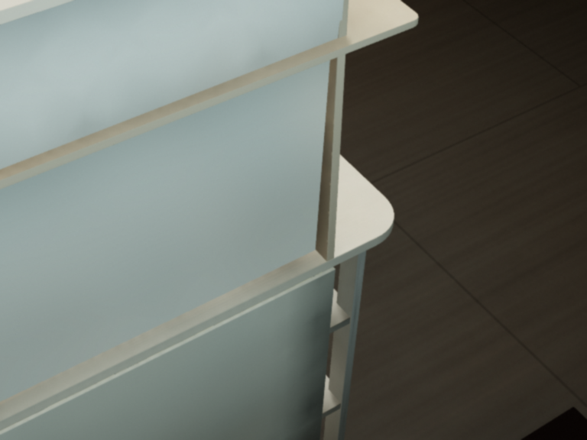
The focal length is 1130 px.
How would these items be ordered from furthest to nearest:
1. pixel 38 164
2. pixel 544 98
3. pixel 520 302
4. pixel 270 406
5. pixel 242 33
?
pixel 544 98 > pixel 520 302 > pixel 270 406 > pixel 242 33 > pixel 38 164

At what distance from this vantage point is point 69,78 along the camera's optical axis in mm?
804

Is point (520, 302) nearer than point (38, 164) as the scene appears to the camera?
No

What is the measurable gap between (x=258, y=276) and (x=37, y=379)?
0.772 feet

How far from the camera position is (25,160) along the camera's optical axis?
826mm

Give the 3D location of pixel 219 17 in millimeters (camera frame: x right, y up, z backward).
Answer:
(-56, 153, -853)

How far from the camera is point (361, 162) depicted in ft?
6.794

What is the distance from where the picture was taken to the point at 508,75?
2.274 meters

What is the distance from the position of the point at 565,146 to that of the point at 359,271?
980 mm

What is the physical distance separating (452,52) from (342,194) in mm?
1200

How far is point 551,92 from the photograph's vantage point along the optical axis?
7.348ft

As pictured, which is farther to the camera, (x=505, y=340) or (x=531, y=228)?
(x=531, y=228)

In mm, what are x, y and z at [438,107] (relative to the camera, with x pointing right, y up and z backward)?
(281, 219, -2193)

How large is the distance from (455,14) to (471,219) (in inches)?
24.60

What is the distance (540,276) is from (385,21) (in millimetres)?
1011

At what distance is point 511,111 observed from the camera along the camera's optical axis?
219.1 cm

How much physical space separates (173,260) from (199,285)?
0.178 ft

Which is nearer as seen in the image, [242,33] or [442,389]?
[242,33]

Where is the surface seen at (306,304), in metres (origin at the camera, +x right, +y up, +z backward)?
(0.014, -0.086, -1.146)

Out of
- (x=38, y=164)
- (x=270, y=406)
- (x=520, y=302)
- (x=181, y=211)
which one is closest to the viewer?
(x=38, y=164)

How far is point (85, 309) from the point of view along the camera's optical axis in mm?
985

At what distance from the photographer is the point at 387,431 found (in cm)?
165.3

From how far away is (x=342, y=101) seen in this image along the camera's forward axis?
3.268ft
